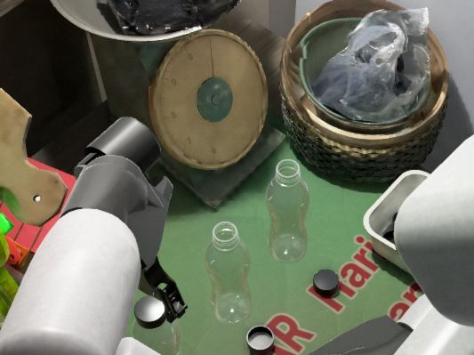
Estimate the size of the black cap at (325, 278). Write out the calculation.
Actual size ≈ 4.3 cm
Edge pixels: (325, 268), (325, 296)
Size in the image = 296 - 268 = 28 px
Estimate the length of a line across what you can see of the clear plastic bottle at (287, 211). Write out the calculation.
Actual size ≈ 5.8 cm
Edge pixels: (267, 211), (307, 211)
Size in the image = 307 - 267 = 40 px
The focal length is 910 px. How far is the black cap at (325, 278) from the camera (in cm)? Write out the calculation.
Distance from the camera = focal length × actual size / size in the image = 910 × 4.3 / 28 = 139.8 cm
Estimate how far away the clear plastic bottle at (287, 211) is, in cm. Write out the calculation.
Distance from the camera = focal length × actual size / size in the image = 910 × 5.8 / 40 = 131.9 cm
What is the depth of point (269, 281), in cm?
142.7
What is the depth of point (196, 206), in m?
1.517
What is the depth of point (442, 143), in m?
1.753
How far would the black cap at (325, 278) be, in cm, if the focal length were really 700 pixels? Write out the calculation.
Distance from the camera = focal length × actual size / size in the image = 700 × 4.3 / 28 = 107.5 cm
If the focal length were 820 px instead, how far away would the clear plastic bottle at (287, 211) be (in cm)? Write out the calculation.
Distance from the camera = focal length × actual size / size in the image = 820 × 5.8 / 40 = 118.9 cm
